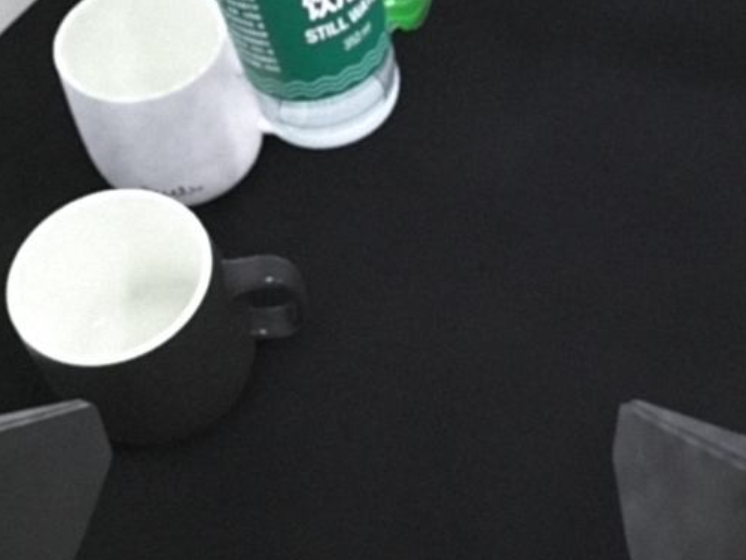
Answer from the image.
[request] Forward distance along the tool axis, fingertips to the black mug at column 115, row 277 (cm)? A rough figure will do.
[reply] 26 cm
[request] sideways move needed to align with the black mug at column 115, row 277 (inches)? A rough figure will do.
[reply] Left: 6 in
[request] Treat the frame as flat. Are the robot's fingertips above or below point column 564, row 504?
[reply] Above
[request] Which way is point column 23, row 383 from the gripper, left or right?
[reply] Left
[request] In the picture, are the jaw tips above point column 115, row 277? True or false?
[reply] False
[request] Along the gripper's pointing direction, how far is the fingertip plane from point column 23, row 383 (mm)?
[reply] 226 mm
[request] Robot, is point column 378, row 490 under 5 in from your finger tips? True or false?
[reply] False
